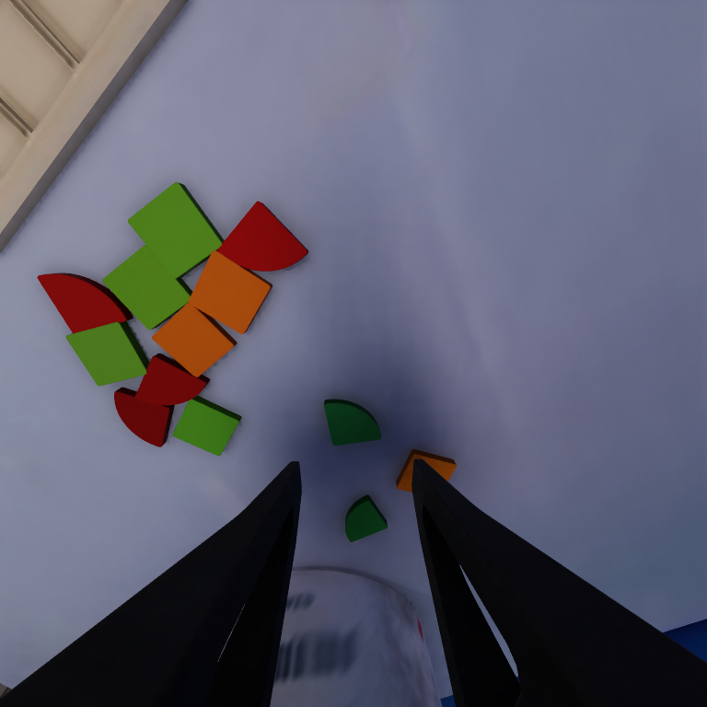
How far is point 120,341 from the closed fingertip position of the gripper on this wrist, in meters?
0.12

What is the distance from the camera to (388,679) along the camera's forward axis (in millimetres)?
151

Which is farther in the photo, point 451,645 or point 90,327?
point 90,327

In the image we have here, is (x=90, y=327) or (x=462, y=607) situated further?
(x=90, y=327)

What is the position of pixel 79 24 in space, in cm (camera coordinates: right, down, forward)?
(-8.7, -10.5, 9.0)

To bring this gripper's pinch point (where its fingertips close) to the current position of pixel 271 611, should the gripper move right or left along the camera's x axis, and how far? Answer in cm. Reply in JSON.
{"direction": "left", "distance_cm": 2.3}

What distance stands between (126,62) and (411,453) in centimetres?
19.4

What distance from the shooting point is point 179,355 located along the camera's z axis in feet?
0.42

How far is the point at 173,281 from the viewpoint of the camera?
0.12 m

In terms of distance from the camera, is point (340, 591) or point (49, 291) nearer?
point (49, 291)

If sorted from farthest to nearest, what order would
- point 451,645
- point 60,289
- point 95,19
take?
point 60,289
point 95,19
point 451,645

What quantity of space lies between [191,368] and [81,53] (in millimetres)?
113

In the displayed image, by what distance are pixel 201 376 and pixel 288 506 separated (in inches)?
3.22

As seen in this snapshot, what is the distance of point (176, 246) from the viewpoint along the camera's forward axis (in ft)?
0.37

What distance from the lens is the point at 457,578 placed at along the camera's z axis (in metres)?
0.08

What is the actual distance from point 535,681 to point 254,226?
135 millimetres

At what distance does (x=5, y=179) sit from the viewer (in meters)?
0.10

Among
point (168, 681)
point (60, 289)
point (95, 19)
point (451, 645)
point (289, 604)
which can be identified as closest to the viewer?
point (168, 681)

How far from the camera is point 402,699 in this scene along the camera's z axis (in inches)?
5.80

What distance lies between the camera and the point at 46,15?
8.9cm

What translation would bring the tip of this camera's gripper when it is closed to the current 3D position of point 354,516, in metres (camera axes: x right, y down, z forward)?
(0.000, 0.053, 0.064)

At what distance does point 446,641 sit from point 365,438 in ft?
0.27

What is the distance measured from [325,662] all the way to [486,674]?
12.9 centimetres

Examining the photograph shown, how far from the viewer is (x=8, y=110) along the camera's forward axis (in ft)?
0.31

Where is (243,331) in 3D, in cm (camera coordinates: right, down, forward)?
(-4.9, -1.0, 12.5)

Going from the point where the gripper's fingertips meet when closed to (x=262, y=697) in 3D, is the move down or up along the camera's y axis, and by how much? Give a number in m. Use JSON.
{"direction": "down", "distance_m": 0.033}

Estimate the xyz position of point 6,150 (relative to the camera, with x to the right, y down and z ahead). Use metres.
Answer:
(-0.125, -0.073, 0.101)
